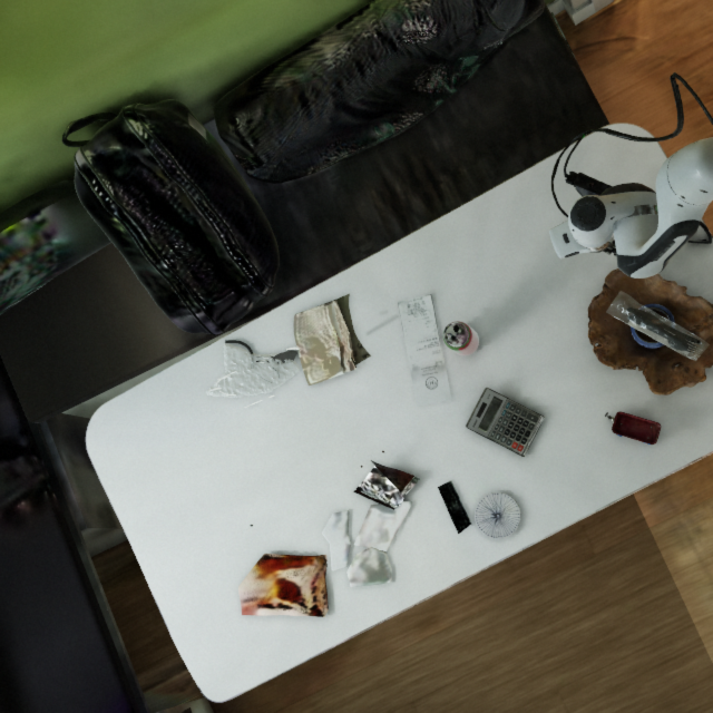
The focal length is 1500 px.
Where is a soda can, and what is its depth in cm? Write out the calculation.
Location: (453, 338)
Edge pixels: (452, 349), (470, 327)
Size in pixels = √((470 - 452)² + (349 - 327)²) = 28 px
Actual size ≈ 6.3 cm
Distance from the camera = focal length × actual size / size in pixels = 1500 × 6.3 / 28 = 337.5 cm
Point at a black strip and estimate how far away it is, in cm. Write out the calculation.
Location: (455, 499)
Edge pixels: (444, 483), (465, 528)
Size in pixels = √((465 - 444)² + (528 - 483)²) = 50 px
Actual size ≈ 11.1 cm
Distance from the camera = focal length × actual size / size in pixels = 1500 × 11.1 / 50 = 333.0 cm
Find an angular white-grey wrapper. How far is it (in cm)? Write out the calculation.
Location: (337, 537)
Edge pixels: (334, 512), (338, 569)
Size in pixels = √((338 - 334)² + (569 - 512)²) = 57 px
Actual size ≈ 12.8 cm
Distance from the camera = focal length × actual size / size in pixels = 1500 × 12.8 / 57 = 336.8 cm
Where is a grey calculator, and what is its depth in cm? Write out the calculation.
Location: (517, 430)
Edge pixels: (475, 406), (534, 437)
Size in pixels = √((534 - 475)² + (437 - 406)²) = 67 px
Actual size ≈ 14.8 cm
Distance from the camera = focal length × actual size / size in pixels = 1500 × 14.8 / 67 = 331.3 cm
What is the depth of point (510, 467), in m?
3.337
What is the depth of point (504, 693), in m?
4.007
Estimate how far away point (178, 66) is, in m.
3.475
